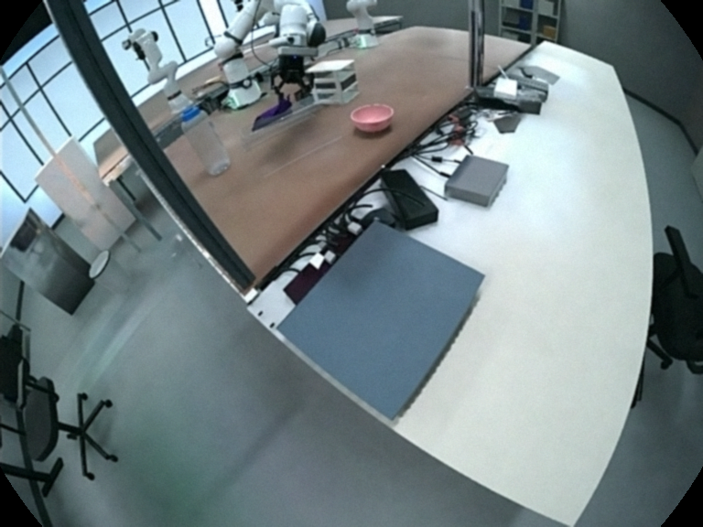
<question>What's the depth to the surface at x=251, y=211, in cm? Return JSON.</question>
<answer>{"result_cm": 70.4}</answer>
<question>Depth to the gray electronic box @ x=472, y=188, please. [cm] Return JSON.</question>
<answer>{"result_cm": 58.4}</answer>
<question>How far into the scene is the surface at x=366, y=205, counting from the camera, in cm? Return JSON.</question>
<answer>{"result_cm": 59.3}</answer>
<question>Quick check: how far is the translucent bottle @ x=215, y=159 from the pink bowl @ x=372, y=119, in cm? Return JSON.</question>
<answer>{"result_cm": 53.8}</answer>
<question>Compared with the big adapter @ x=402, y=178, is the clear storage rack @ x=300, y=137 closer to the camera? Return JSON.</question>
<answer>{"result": false}</answer>
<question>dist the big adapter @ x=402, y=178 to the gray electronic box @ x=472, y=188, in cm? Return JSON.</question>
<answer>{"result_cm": 16.8}</answer>
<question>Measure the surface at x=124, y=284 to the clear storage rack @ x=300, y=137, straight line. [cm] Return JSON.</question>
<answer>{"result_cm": 190.2}</answer>
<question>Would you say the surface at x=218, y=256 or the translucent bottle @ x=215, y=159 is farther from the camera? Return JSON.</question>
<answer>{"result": "translucent bottle @ x=215, y=159"}</answer>
